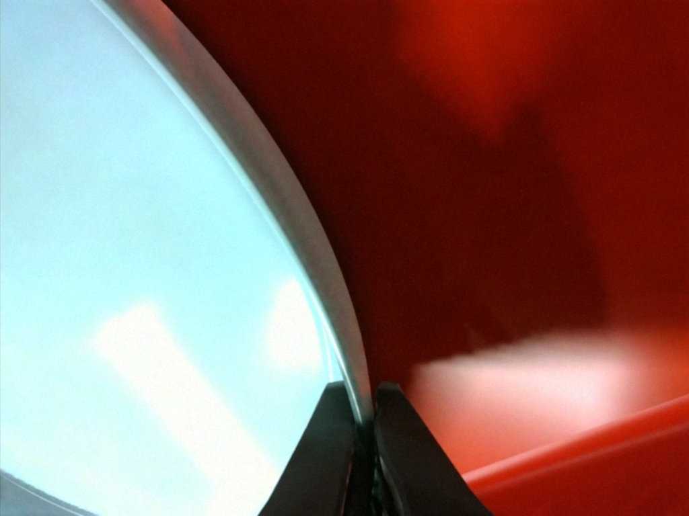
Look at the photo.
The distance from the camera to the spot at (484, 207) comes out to 8.6 centimetres.
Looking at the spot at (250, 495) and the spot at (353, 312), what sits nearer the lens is the spot at (353, 312).
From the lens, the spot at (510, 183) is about 8.3 centimetres away.
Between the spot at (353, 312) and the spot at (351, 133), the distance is 2.6 centimetres.
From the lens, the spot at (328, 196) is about 9.5 centimetres away.
